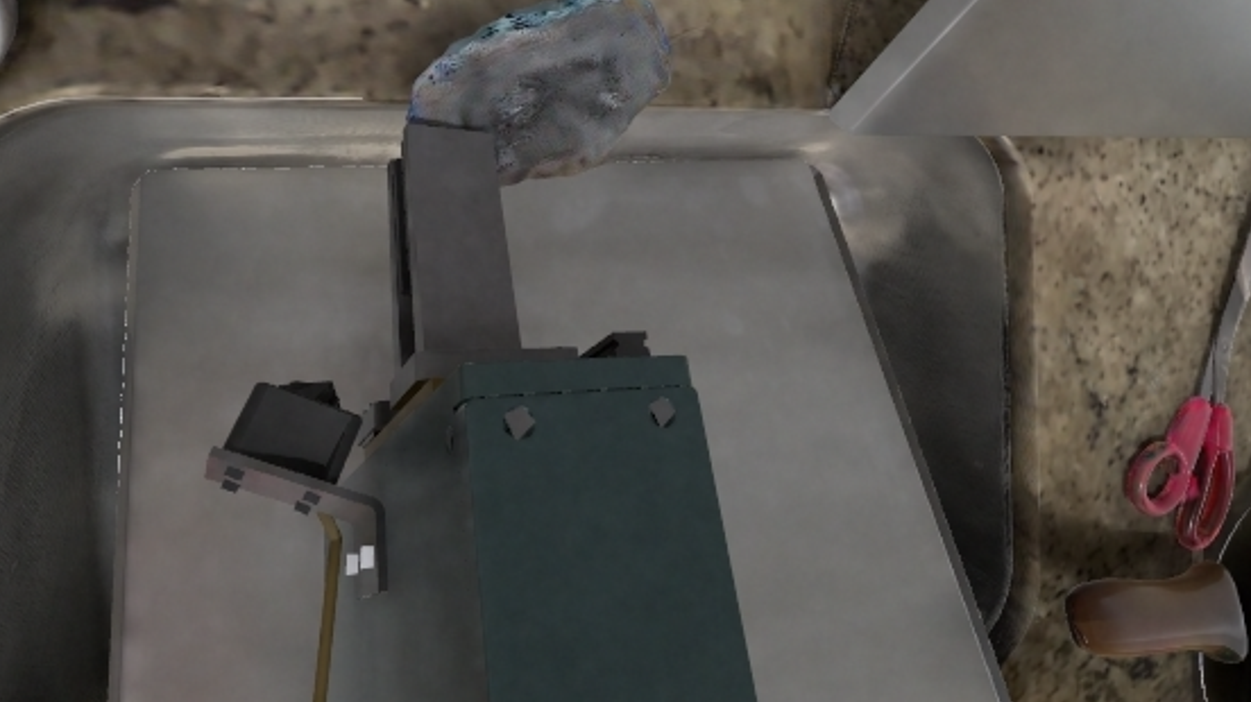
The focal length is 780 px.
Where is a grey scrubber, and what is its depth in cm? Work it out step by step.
Location: (529, 89)
Opposite edges: (505, 15), (583, 171)
Size in pixels = √((583 - 505)² + (171 - 15)²) = 174 px
Actual size ≈ 5.2 cm
Depth = focal length · actual size / size in pixels = 780 · 5.2 / 174 = 23.3 cm
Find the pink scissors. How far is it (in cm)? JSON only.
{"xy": [1186, 447], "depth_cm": 44.3}
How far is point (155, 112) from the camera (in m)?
0.280
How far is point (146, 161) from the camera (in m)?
0.353
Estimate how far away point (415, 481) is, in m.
0.146
